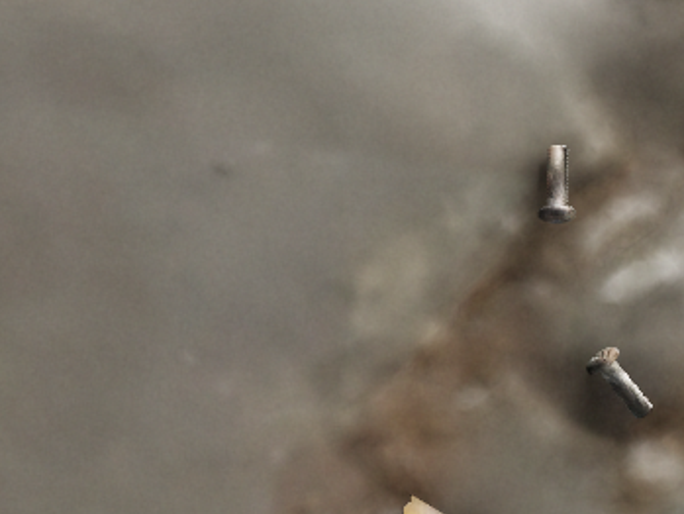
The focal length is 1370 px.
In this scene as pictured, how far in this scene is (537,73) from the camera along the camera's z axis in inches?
10.31

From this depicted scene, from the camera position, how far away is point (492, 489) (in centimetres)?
25.5

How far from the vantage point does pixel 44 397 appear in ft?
0.77

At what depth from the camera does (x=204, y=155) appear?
0.805 ft

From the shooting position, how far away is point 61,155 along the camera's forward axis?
9.46 inches

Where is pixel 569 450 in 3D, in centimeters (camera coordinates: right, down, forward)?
(4.3, 3.7, 26.0)

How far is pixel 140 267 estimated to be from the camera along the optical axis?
240 mm

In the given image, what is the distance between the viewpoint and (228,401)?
0.794 feet

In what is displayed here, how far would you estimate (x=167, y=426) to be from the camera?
0.24 metres

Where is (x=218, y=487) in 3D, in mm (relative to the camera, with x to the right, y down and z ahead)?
(-22, 41, 239)

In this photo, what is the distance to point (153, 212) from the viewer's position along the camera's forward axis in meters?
0.24
